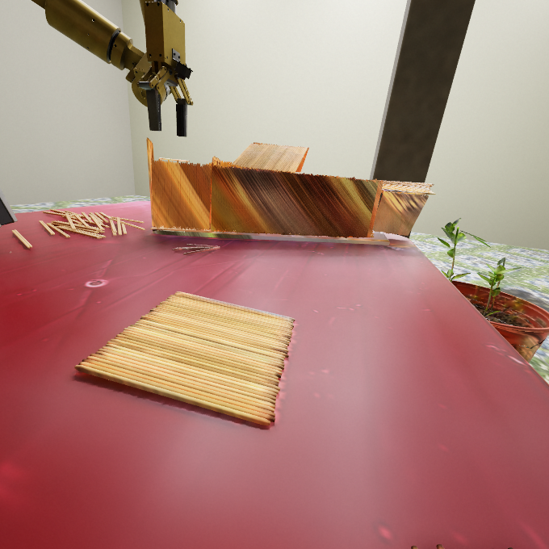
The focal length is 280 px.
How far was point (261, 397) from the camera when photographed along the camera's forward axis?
3.45 inches

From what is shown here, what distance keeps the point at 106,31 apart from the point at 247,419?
2.872 feet

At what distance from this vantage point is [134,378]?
0.287ft

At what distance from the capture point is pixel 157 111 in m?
0.555

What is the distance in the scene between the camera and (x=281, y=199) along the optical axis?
0.916 feet

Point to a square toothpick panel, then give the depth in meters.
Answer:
(199, 359), 0.100 meters

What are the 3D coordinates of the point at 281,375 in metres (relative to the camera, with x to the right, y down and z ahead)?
(0.002, 0.036, 0.099)

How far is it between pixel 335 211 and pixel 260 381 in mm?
238

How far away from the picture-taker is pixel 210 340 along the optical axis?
0.112 meters

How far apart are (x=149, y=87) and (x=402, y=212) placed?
52.3 cm

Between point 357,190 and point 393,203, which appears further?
point 393,203

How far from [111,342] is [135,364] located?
0.056 ft

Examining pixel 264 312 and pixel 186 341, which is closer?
pixel 186 341

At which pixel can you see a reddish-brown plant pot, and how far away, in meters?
(520, 314), 0.886 meters

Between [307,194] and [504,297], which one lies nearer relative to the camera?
[307,194]

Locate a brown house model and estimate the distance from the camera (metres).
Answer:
(198, 195), 0.262 metres

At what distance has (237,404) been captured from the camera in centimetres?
8.4

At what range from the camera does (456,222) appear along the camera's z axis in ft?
2.457

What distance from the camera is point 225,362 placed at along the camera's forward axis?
3.99 inches

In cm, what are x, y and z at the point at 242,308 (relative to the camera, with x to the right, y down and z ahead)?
(-1.7, 1.8, 14.0)
